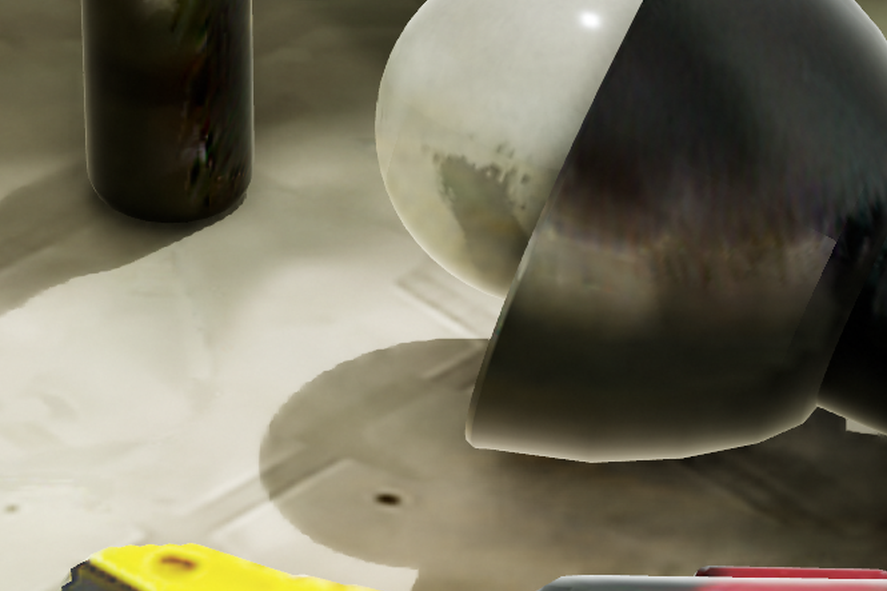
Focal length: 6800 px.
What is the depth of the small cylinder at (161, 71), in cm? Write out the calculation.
True span ≈ 2.9 cm
Edge pixels: (84, 72), (253, 70)
Span in pixels = √((253 - 84)² + (72 - 70)²) = 169 px
Depth = focal length × true span / span in pixels = 6800 × 2.9 / 169 = 116.7 cm
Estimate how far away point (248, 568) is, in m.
1.066
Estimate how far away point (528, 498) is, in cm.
110.4
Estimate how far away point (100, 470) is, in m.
1.108
